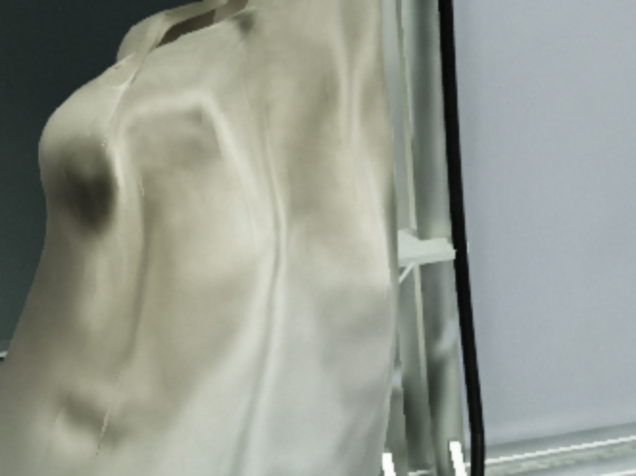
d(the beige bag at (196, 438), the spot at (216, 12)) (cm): 12
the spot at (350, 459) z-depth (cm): 107
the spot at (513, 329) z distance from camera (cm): 115
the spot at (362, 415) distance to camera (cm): 107
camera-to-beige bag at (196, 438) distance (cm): 103
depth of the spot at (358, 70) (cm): 103
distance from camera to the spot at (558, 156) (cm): 112
